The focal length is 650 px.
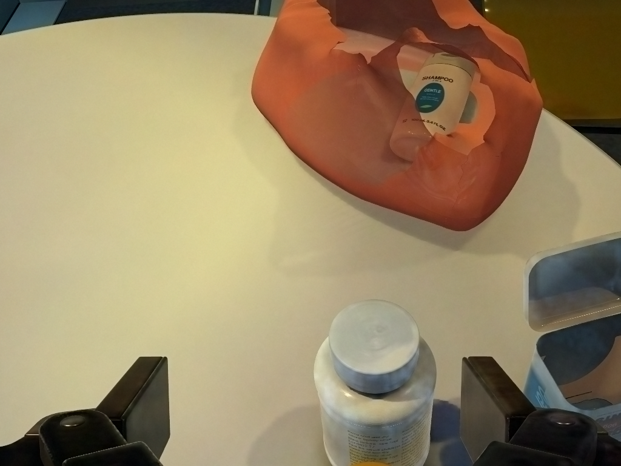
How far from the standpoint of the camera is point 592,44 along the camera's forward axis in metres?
1.223

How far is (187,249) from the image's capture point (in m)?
0.458

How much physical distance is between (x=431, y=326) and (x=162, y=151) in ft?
0.888

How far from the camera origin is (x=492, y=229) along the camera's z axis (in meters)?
0.447

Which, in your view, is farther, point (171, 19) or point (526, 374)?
point (171, 19)

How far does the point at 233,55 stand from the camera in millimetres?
635

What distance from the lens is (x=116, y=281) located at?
443 mm

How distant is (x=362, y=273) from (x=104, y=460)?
343 millimetres

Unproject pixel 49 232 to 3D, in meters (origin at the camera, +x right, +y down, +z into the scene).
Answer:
(-0.193, -0.001, 0.483)

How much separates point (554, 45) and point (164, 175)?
95.1 cm

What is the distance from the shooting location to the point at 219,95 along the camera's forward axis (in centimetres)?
58.9

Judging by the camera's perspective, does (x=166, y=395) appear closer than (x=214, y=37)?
Yes

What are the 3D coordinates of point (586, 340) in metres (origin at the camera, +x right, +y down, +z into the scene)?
(0.126, 0.049, 0.300)

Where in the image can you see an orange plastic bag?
(296, 53)

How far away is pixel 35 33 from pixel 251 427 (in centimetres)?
53.6

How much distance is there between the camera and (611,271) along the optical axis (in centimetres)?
29.3

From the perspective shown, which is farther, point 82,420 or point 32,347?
point 32,347

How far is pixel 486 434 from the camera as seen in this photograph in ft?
0.449
